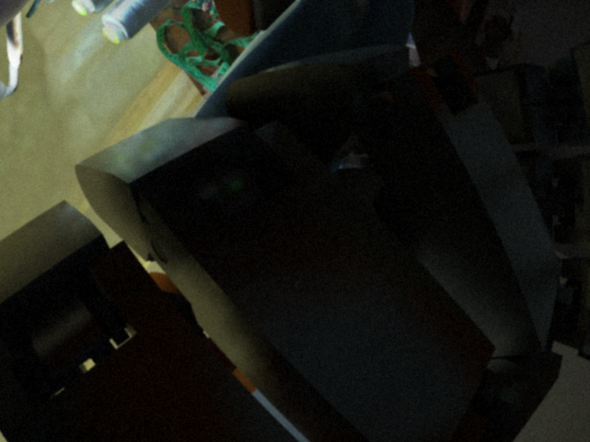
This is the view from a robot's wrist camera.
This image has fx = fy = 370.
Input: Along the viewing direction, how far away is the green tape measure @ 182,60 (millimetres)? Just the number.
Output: 583
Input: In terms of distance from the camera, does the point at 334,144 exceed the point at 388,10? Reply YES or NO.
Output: NO
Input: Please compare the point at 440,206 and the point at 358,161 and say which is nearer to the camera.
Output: point at 440,206
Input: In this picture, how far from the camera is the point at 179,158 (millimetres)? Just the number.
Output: 63
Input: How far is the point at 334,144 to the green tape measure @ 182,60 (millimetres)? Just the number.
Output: 611
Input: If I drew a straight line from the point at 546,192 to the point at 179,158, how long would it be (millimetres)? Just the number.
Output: 125
